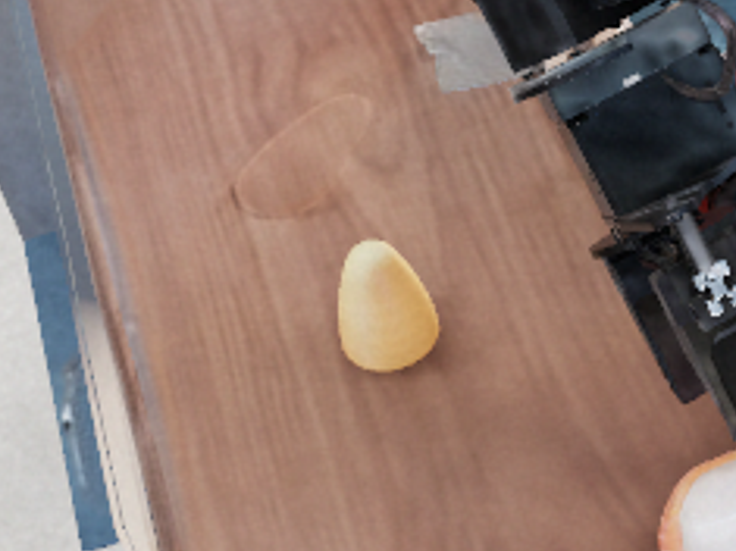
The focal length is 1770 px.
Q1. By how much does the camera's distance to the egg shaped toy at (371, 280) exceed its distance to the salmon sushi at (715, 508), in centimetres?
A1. 7.9cm.

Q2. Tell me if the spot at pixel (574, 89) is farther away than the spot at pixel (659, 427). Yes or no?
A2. No.

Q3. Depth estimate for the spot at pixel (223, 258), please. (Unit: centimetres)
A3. 67.0cm.

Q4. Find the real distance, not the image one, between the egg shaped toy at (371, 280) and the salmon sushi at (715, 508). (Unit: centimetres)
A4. 14.5cm.

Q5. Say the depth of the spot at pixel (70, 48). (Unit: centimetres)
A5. 77.4cm.

